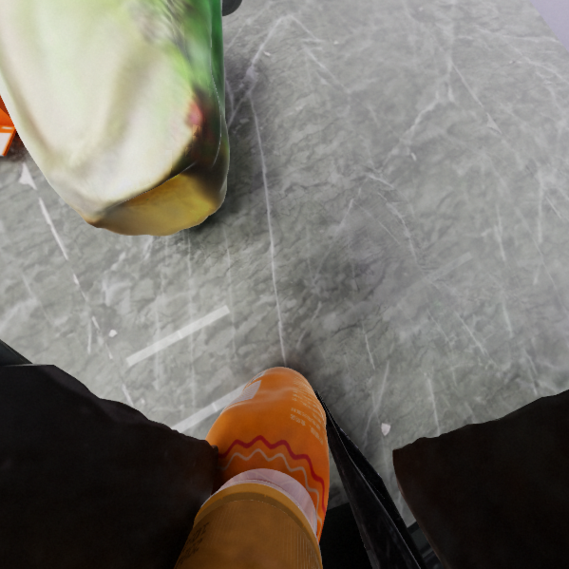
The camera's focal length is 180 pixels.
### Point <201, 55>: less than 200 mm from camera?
yes

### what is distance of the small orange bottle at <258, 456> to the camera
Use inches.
2.5 in

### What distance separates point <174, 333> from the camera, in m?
0.151 m

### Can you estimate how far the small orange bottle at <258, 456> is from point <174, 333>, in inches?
4.9 in

